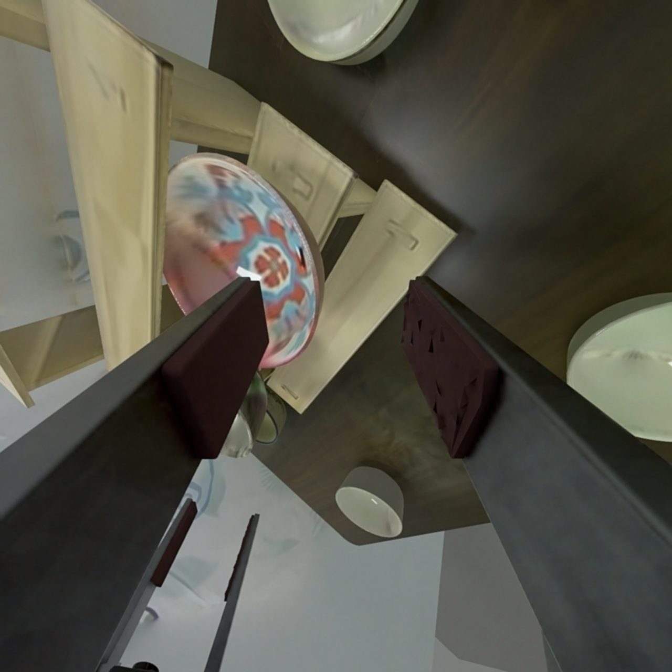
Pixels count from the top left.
Quick check: fingertips to the surface at (x=340, y=6), along the approach axis, how far (metres)? Roughly is fine. Just the number.
0.21
alignment move for the surface at (x=340, y=6) (metres)? Roughly is fine. Just the number. Count right and up as positive.
[+0.00, +0.15]
How far is the surface at (x=112, y=305) beyond where the jaws currently end, along the gripper axis (metres)? Roughly is fine. Just the number.
0.12
Horizontal alignment with the surface at (x=142, y=77) requires moving which way, left or right?
left
Compute the distance along the gripper's forward axis from the finger tips to the surface at (x=142, y=77). Report lengths in metres. Roughly is fine. Just the number.
0.07
The surface at (x=142, y=77): how far above or below the gripper axis, as the wrist camera sees it (metres)? Roughly is fine. Just the number. Count up as positive.
+0.07
